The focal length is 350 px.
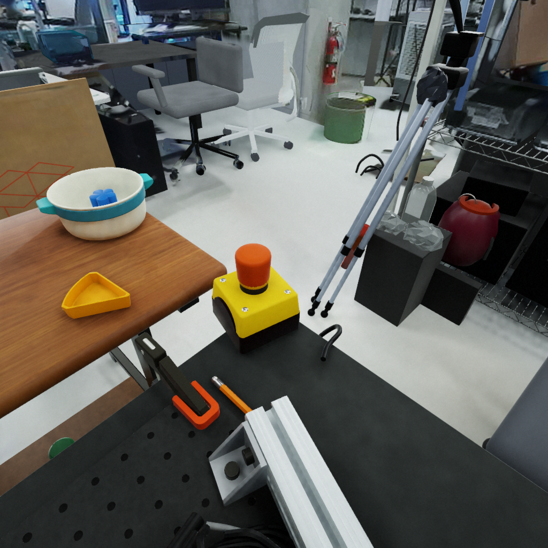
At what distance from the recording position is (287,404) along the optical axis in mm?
295

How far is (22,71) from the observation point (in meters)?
1.131

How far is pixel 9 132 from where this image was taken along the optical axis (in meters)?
0.522

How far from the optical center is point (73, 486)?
280mm

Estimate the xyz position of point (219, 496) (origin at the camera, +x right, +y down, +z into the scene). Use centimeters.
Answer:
(-4.3, 17.5, 27.7)

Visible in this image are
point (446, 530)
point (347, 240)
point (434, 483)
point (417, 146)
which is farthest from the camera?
point (347, 240)

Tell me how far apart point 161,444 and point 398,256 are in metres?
1.093

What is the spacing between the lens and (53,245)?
513mm

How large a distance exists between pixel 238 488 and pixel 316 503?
2.29 inches

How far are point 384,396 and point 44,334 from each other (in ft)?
1.222

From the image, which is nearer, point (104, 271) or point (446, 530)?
point (446, 530)

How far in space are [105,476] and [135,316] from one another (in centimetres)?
17.4

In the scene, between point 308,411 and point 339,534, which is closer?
point 339,534

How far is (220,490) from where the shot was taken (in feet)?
0.906

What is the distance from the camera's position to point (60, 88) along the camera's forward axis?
0.540m

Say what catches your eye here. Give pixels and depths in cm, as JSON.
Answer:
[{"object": "yellow orange triangular container", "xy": [91, 298], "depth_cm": 42.7}, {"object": "yellow emergency stop box", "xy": [265, 306], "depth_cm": 37.5}, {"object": "orange pencil", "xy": [226, 390], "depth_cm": 35.3}]

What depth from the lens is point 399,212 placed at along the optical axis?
4.649 ft

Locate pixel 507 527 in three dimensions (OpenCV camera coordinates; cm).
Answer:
(18.3, 19.9, 27.7)
